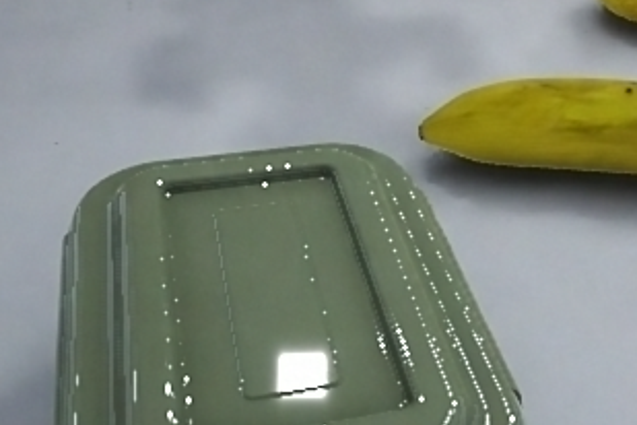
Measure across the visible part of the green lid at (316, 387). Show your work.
Physical size ≈ 10.4 cm
Edges: (51, 417), (508, 366)
Apparent size = √((508 − 51)² + (417 − 366)²) = 460 px
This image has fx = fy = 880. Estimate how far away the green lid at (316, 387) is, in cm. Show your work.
Distance = focal length × physical size ÷ apparent size = 880 × 10.4 ÷ 460 = 19.9 cm
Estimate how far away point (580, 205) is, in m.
0.35
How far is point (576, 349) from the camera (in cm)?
29.1
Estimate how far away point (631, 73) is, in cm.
44.5
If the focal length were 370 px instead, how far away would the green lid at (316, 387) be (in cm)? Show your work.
Distance = focal length × physical size ÷ apparent size = 370 × 10.4 ÷ 460 = 8.4 cm
